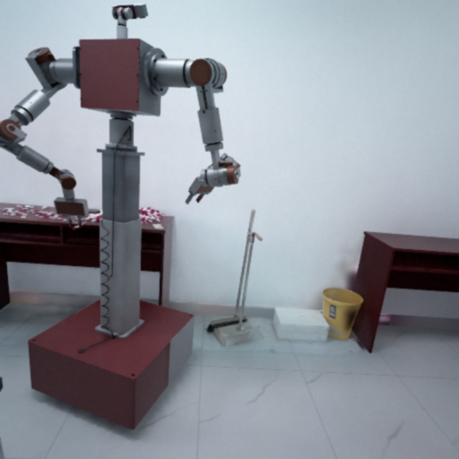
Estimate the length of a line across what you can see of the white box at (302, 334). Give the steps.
Actual size ≈ 35.5 cm
Edge pixels: (274, 325), (323, 342)
Size in the image = √((323 - 274)² + (342 - 325)²) = 52 px
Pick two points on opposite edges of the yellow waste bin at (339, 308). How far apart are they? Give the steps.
Actual size ≈ 37.5 cm
Edge pixels: (342, 288), (342, 340)
Size in the image = 340 - 288 = 52 px
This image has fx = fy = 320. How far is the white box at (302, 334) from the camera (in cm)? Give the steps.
Distance from the camera = focal length · actual size / size in the image = 320 · 35.5 / 52 = 218.5 cm
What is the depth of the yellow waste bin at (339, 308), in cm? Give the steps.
Distance from the camera = focal length · actual size / size in the image = 320 · 37.5 / 52 = 230.8 cm
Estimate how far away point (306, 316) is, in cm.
228.1
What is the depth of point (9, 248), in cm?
222.9
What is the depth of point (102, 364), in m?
1.341
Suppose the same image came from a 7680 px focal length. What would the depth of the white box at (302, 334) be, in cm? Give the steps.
Distance from the camera = focal length · actual size / size in the image = 7680 · 35.5 / 52 = 5243.1 cm
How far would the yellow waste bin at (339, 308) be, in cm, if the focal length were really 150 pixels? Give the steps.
Distance from the camera = focal length · actual size / size in the image = 150 · 37.5 / 52 = 108.2 cm
